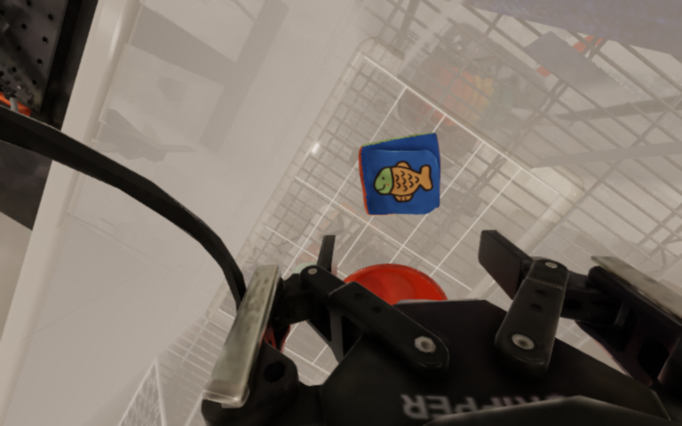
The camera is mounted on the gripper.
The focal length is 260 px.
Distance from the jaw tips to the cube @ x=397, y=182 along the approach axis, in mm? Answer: about 89 millimetres
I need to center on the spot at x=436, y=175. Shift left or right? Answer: right
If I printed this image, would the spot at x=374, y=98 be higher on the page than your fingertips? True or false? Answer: true
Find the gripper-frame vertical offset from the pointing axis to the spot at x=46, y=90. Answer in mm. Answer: up: 104 millimetres
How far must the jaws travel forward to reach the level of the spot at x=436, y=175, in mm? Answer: about 87 millimetres
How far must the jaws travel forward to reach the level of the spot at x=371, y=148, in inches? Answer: about 4.3 inches
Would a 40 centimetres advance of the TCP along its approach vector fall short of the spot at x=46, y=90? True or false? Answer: false
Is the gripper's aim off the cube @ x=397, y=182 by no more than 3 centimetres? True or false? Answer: true
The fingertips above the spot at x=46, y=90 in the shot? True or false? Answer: false
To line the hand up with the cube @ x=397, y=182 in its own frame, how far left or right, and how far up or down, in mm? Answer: right: 10 millimetres, then up: 15 millimetres
